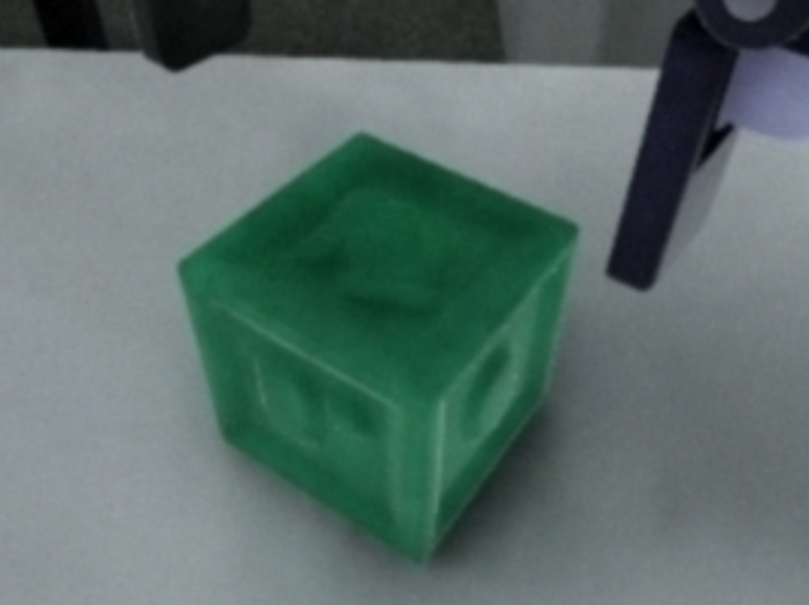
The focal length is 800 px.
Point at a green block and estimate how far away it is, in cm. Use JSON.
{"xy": [433, 351], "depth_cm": 13.1}
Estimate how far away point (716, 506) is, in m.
0.175
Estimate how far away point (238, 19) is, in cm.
14.9
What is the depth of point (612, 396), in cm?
19.5
